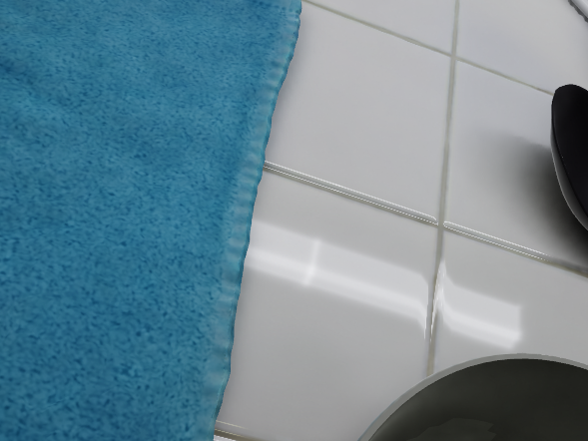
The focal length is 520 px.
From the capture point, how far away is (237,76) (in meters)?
0.24

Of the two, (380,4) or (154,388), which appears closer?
(154,388)

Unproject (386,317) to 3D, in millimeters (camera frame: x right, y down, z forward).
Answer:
(38, 40, 214)

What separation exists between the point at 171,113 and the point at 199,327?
9.4cm

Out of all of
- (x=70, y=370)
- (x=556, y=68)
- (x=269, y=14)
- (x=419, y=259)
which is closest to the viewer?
(x=70, y=370)

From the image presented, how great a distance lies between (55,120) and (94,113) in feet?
0.05

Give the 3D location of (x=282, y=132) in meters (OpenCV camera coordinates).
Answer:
(-0.006, -0.041, 0.239)

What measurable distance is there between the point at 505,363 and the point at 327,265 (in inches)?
3.37

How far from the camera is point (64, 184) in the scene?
194mm

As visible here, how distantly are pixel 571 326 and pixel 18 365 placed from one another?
0.23 meters

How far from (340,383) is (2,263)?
130mm

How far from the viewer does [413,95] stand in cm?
27.3

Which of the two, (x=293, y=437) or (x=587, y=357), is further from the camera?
(x=587, y=357)

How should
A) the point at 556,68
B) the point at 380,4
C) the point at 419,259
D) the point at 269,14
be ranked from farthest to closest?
the point at 556,68 → the point at 380,4 → the point at 269,14 → the point at 419,259

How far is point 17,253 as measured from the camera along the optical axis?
0.585 ft

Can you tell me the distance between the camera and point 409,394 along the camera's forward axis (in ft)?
0.43

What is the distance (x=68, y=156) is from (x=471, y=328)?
18.1 centimetres

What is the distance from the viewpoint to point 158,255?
193mm

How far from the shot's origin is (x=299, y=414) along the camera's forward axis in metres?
0.19

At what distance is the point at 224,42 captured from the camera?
0.796ft

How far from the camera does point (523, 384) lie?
16.0 centimetres

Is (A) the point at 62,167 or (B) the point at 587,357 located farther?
(B) the point at 587,357

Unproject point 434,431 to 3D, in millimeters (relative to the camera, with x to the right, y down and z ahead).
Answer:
(48, 73, 179)
